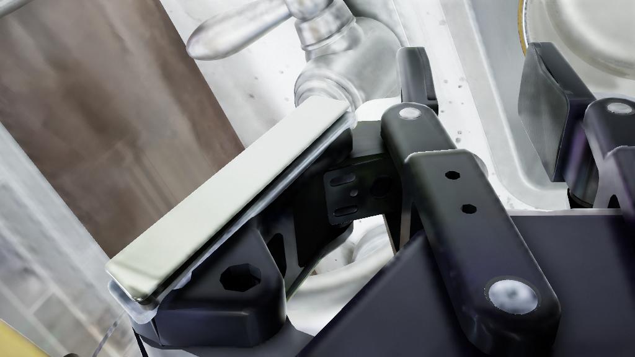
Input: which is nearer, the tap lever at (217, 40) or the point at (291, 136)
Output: The point at (291, 136) is closest.
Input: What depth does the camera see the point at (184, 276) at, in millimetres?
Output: The camera is 84mm from the point at (184, 276).
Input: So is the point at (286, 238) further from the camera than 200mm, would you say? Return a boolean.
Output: false
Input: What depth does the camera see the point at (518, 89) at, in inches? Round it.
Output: It's about 13in away.
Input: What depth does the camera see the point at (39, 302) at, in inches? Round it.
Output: It's roughly 11in from the lens.
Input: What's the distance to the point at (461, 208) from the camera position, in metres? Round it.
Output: I'd estimate 0.09m.
